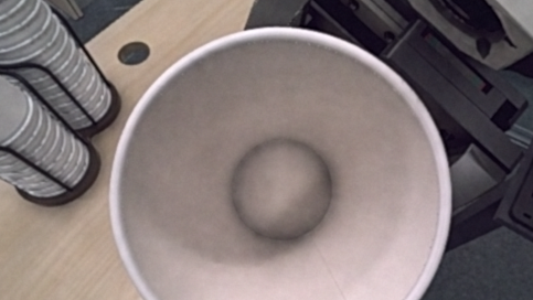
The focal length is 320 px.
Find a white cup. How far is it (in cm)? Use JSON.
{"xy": [264, 193], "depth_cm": 18.4}
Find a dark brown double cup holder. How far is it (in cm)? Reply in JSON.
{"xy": [86, 181], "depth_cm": 41.3}
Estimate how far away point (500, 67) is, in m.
0.07
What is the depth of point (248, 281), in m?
0.12
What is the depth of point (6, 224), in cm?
40.4
